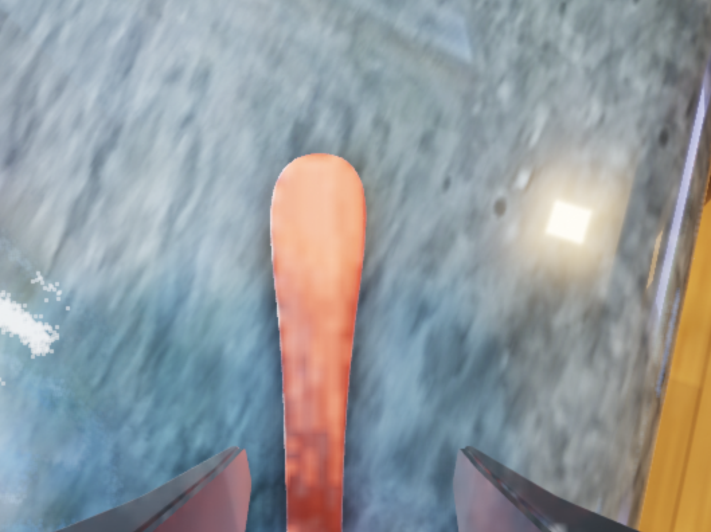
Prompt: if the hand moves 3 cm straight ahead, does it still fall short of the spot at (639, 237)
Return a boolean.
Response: True

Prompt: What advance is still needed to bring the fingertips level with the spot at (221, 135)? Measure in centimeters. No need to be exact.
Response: 8 cm

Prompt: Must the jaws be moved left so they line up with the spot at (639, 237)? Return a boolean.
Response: False

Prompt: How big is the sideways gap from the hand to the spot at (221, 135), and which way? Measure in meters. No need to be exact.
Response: 0.03 m left

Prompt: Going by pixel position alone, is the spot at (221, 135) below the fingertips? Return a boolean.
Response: False

